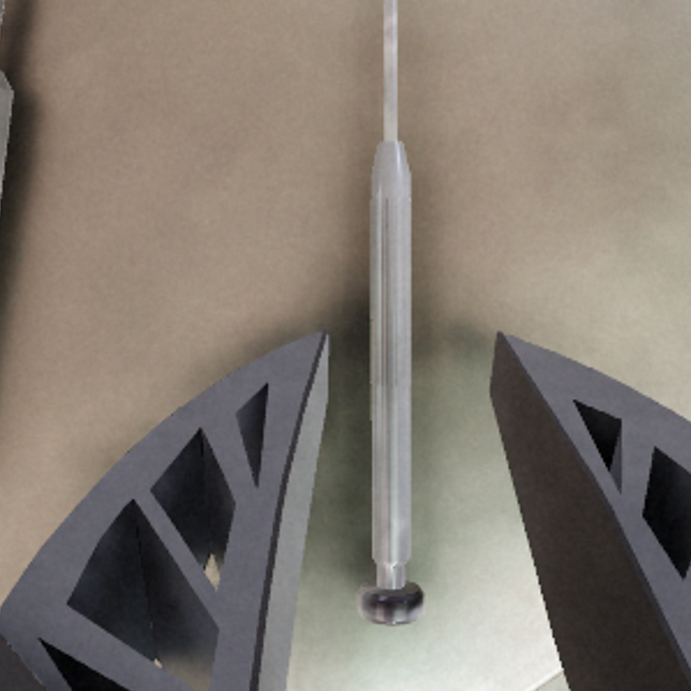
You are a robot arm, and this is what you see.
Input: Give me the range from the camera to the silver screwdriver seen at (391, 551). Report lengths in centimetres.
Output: 15.0 cm.
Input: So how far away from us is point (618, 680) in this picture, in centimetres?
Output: 9.0 cm.
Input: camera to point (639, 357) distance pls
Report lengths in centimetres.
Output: 15.6 cm.
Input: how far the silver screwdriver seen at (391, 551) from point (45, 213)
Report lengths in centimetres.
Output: 7.6 cm.
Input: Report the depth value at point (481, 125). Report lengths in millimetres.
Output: 152 mm.
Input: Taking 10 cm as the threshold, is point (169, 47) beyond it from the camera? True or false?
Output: True.
